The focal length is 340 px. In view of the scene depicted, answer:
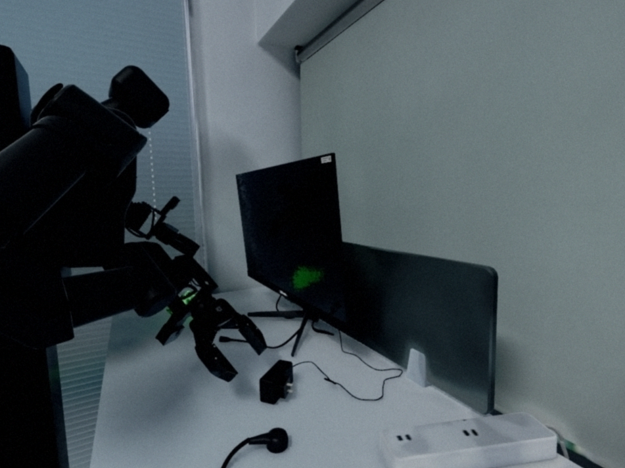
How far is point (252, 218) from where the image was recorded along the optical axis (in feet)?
3.68

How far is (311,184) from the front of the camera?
0.75m

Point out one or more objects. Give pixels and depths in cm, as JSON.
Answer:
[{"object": "grey desk divider panel", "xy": [404, 306], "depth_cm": 72.6}, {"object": "black power adapter", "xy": [272, 386], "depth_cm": 62.5}, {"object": "computer monitor", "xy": [298, 197], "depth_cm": 81.3}, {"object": "white power strip", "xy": [482, 450], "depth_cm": 47.2}]

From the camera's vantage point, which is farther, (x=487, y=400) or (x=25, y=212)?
(x=487, y=400)

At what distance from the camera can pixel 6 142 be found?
0.61 m

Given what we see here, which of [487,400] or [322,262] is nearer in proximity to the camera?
[487,400]

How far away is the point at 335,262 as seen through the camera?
712 millimetres

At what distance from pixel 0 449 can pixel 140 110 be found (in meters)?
0.72

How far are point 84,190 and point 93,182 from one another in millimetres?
107

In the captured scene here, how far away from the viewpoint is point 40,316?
1.243 ft

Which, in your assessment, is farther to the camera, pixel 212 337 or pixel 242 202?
pixel 242 202

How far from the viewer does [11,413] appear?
642mm

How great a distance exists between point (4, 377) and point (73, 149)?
492mm

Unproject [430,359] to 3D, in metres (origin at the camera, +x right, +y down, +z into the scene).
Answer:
(0.232, 0.247, 0.673)

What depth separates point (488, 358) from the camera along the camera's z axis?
1.854 ft

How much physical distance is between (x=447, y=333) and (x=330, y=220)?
308 mm

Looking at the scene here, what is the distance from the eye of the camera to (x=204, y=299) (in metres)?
0.66

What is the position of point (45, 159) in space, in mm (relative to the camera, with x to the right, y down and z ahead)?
(-351, -98, 437)
